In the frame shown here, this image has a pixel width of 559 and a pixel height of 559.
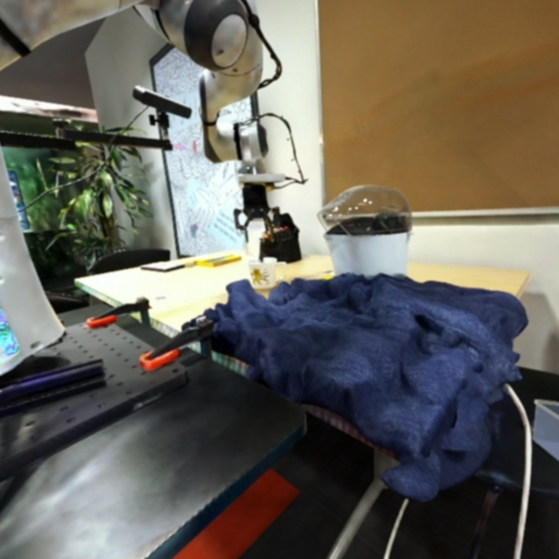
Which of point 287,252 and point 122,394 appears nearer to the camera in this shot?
point 122,394

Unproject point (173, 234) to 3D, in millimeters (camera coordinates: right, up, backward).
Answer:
(-943, 401, -2660)

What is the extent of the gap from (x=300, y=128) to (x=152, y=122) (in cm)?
88.1

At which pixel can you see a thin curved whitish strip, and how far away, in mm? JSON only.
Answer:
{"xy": [527, 436], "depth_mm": 459}

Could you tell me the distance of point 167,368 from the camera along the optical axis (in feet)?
1.15

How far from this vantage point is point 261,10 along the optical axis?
4.821 feet

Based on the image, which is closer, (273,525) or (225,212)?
(273,525)

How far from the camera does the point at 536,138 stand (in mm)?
873

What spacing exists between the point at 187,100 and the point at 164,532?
2357 millimetres

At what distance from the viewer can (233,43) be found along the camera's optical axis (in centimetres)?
42.7

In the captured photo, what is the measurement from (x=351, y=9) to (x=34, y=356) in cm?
150.8

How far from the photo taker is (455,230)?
1.08 m

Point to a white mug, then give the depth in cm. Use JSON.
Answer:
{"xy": [264, 272], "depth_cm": 91.8}

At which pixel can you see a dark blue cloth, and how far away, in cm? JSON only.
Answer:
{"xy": [293, 346], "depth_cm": 40.1}

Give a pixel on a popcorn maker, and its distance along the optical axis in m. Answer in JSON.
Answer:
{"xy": [355, 250], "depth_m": 0.569}

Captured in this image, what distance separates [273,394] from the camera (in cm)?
30.8

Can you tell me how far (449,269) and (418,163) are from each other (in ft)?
1.36

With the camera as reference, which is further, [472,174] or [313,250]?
[313,250]

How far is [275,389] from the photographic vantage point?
37.7cm

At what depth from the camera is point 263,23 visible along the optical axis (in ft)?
4.85

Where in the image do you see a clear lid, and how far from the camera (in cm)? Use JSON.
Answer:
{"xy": [378, 199], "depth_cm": 54.4}

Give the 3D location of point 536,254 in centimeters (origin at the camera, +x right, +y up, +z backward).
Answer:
(80.8, 7.9, -94.0)
